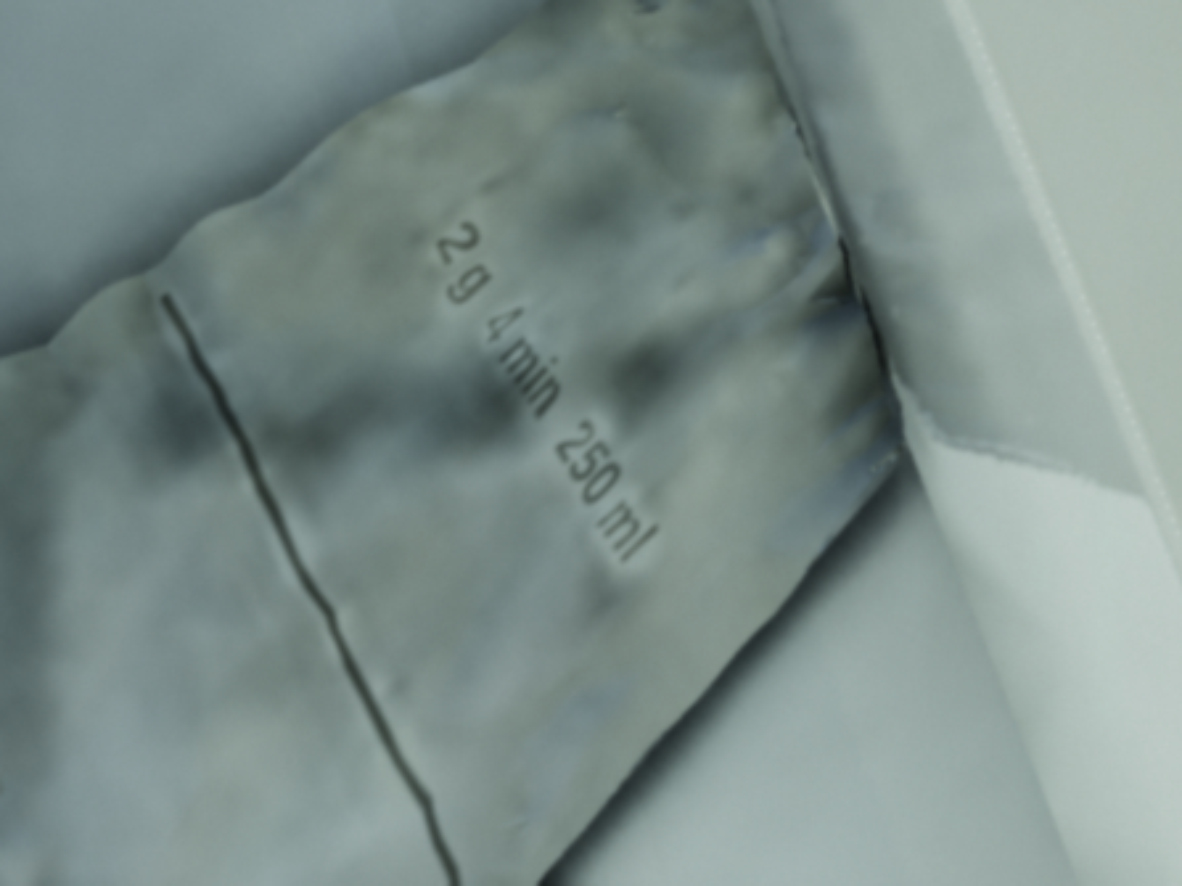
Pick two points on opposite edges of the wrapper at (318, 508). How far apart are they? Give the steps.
Actual size: about 7.9 cm
Endpoints: (161, 262), (549, 870)
Apparent size = sqrt((549 - 161)^2 + (870 - 262)^2) = 721 px
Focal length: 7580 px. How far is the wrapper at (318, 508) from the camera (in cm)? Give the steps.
Distance = focal length * actual size / apparent size = 7580 * 7.9 / 721 = 83.1 cm
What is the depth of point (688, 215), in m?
0.80
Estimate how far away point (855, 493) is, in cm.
79.0
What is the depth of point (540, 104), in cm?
80.8
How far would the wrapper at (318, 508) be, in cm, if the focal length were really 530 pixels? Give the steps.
Distance = focal length * actual size / apparent size = 530 * 7.9 / 721 = 5.8 cm
